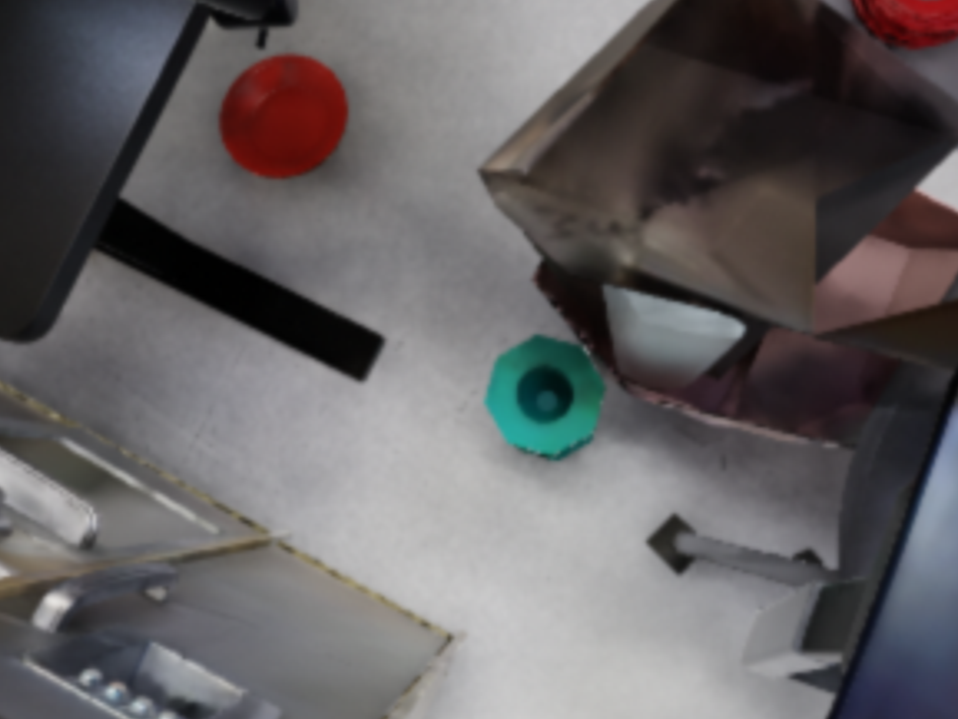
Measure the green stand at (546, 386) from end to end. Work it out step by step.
True size: about 12.9 cm
Opposite edges: (529, 453), (559, 341)
Size in pixels = sqrt((559 - 529)^2 + (453 - 341)^2) = 116 px
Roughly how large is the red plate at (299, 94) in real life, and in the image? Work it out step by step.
True size: about 17.6 cm
Opposite edges: (238, 162), (331, 69)
Size in pixels = sqrt((331 - 238)^2 + (162 - 69)^2) = 132 px
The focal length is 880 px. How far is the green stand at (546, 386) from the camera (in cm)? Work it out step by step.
Distance from the camera = focal length * true size / size in pixels = 880 * 12.9 / 116 = 97.9 cm
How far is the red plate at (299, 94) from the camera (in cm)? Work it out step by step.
Distance from the camera = focal length * true size / size in pixels = 880 * 17.6 / 132 = 117.3 cm
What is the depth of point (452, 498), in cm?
118.0
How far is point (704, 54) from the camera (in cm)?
65.0
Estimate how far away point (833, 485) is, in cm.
116.6
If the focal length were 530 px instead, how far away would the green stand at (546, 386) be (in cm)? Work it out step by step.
Distance from the camera = focal length * true size / size in pixels = 530 * 12.9 / 116 = 58.9 cm
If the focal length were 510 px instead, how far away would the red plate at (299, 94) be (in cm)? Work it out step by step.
Distance from the camera = focal length * true size / size in pixels = 510 * 17.6 / 132 = 68.0 cm
